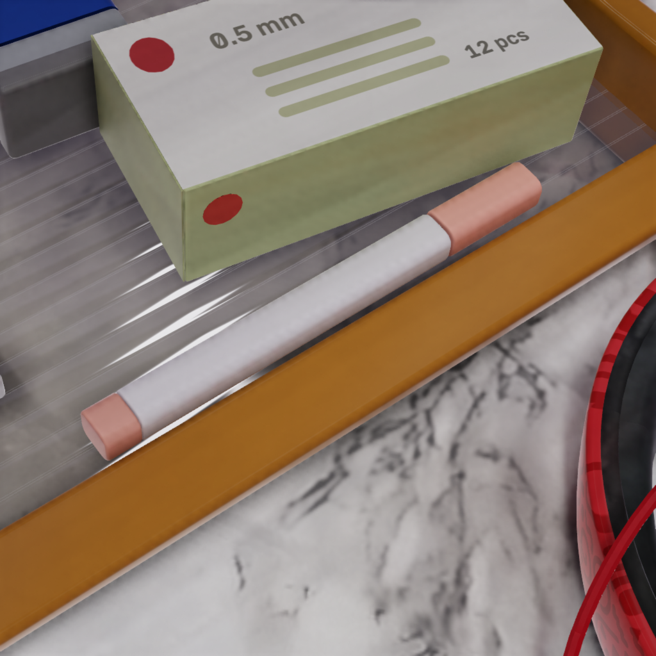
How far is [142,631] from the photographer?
28.6 cm

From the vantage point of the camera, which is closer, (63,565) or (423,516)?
(63,565)

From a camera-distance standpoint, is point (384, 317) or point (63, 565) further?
point (384, 317)

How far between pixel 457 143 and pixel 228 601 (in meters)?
0.123

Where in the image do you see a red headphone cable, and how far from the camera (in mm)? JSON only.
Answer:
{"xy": [606, 565], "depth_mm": 246}

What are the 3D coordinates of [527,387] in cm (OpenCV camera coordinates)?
(5.0, 1.5, 32.9)

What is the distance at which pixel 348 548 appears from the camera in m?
0.301

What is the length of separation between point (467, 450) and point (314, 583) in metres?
0.051

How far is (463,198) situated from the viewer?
32.3 centimetres

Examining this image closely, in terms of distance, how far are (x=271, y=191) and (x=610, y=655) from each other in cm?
12.6

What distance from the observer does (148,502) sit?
0.279 m

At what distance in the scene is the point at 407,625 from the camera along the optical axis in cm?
29.2

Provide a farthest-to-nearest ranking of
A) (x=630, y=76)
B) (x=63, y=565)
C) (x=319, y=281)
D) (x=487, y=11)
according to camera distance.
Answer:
(x=630, y=76) → (x=487, y=11) → (x=319, y=281) → (x=63, y=565)

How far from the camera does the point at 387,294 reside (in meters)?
0.315

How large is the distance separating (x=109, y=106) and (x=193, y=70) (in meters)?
0.025

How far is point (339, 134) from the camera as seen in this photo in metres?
0.299

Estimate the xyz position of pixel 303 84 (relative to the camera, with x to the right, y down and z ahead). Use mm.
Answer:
(-6, -57, 306)

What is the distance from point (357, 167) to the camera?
12.23 inches
